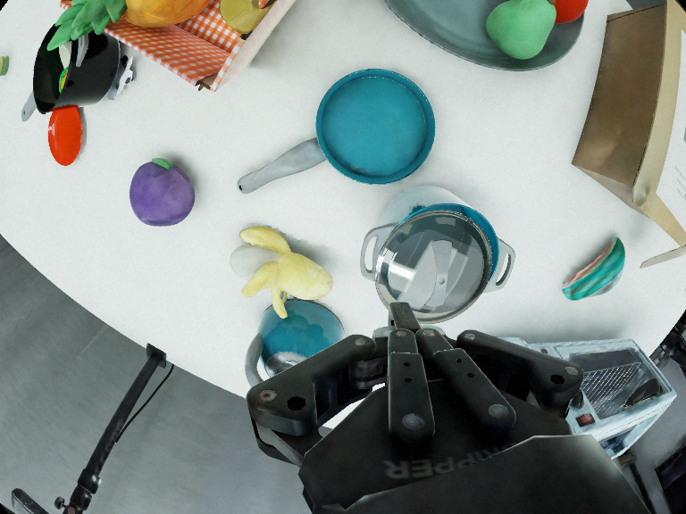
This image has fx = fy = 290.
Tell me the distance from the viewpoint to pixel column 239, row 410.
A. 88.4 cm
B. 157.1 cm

A.

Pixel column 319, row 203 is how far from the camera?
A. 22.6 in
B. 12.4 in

B.

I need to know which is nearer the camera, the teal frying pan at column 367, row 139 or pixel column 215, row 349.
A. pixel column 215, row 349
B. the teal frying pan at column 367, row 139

B.

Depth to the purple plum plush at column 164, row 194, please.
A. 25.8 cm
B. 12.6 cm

A.

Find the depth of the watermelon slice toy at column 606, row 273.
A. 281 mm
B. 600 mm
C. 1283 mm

A.

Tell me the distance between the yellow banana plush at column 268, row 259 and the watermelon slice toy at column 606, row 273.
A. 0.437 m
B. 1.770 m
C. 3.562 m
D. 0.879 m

A.

